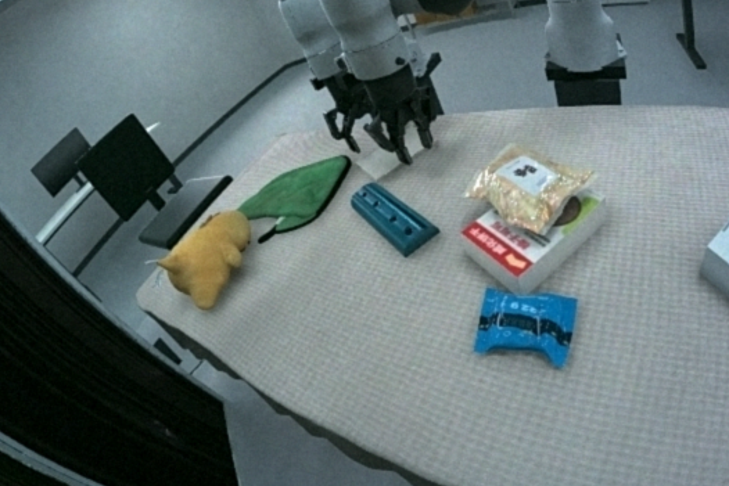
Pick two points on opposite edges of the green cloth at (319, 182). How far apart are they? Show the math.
Physical size ≈ 19.7 cm
Endpoints: (267, 217), (351, 161)
Apparent size = √((351 − 267)² + (217 − 161)²) = 101 px
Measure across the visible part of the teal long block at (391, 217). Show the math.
Physical size ≈ 5.8 cm
Endpoints: (378, 232), (406, 203)
Apparent size = √((406 − 378)² + (232 − 203)²) = 40 px
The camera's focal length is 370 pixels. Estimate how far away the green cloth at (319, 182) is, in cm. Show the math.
Depth = focal length × physical size / apparent size = 370 × 19.7 / 101 = 72.2 cm
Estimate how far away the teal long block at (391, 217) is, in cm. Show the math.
Depth = focal length × physical size / apparent size = 370 × 5.8 / 40 = 53.6 cm
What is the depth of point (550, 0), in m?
0.537
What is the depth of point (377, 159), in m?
0.681
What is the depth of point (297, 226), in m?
0.647
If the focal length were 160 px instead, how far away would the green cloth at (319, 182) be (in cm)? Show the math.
Depth = focal length × physical size / apparent size = 160 × 19.7 / 101 = 31.2 cm
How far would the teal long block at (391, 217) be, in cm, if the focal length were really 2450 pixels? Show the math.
Depth = focal length × physical size / apparent size = 2450 × 5.8 / 40 = 355.2 cm
